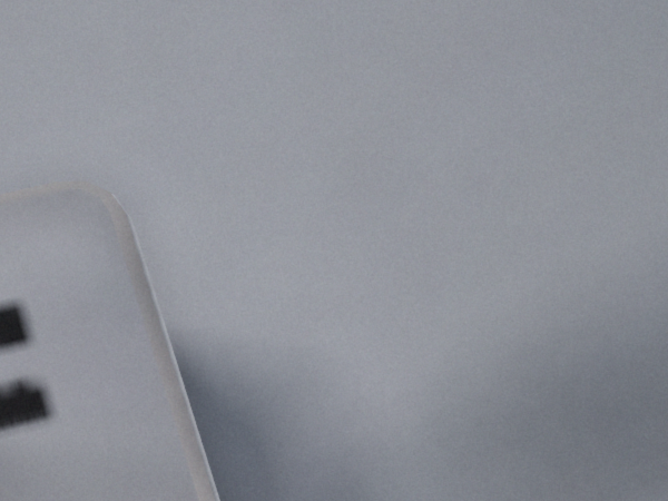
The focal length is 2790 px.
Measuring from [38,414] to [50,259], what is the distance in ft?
0.082

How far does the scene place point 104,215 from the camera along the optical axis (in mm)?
393

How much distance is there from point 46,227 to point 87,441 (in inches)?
1.40

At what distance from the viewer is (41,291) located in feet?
1.264

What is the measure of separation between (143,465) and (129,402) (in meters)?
0.010

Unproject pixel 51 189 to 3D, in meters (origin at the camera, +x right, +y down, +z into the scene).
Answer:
(-0.040, -0.009, 0.395)

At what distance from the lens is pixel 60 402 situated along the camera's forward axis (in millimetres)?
375

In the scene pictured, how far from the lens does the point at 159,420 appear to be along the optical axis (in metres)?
0.374

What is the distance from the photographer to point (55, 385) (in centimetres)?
37.7

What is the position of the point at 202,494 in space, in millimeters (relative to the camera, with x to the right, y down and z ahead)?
(-17, 32, 367)

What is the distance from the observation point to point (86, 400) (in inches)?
14.78

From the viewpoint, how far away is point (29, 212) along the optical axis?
39.3cm

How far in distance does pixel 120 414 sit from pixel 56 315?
18 mm

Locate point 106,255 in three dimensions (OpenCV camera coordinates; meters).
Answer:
(-0.032, 0.001, 0.389)

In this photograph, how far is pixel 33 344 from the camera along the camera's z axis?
38.0 centimetres

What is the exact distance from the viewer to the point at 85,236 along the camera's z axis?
1.281 ft

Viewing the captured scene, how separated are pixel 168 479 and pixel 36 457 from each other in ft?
0.059

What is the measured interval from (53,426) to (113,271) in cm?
2.6
